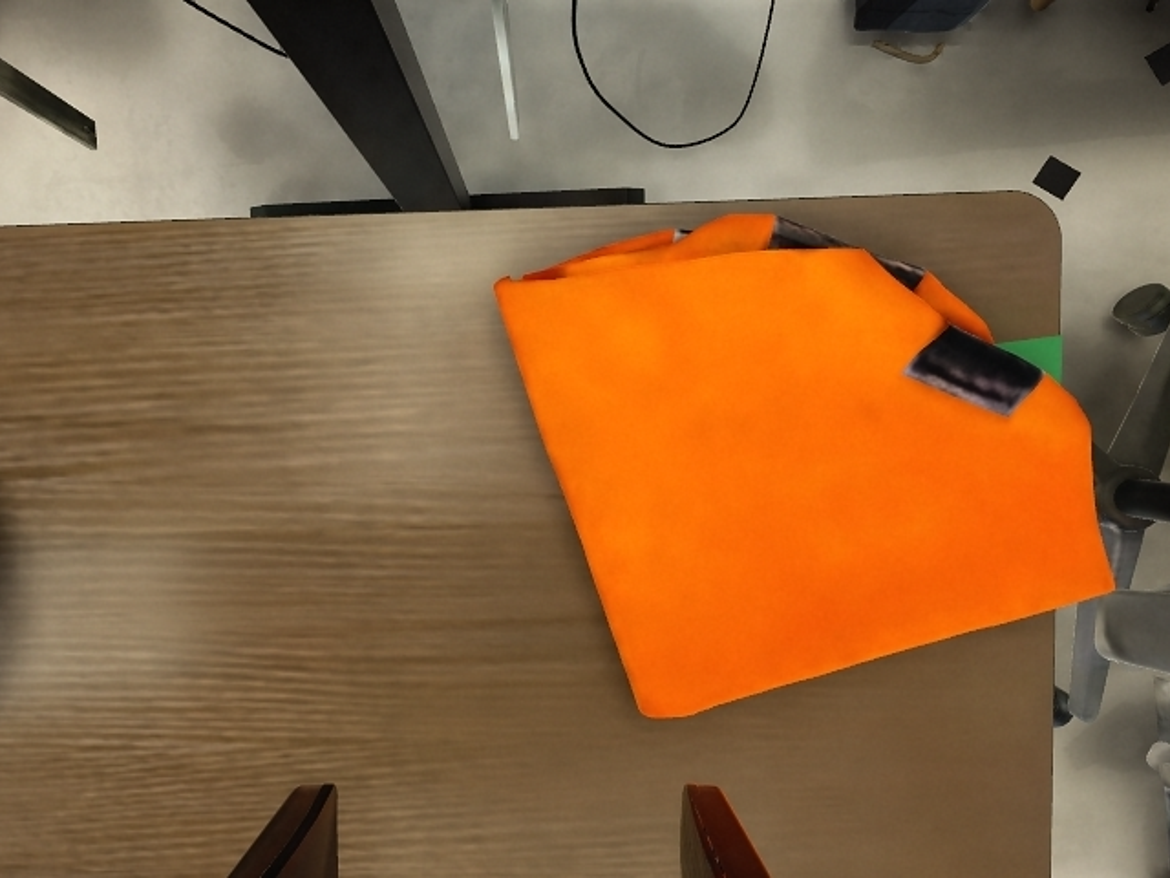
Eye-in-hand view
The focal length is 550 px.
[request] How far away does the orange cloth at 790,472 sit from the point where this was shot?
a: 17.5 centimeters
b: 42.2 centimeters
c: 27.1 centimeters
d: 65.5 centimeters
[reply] a
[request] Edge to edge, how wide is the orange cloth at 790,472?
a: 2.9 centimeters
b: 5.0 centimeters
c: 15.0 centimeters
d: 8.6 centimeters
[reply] c
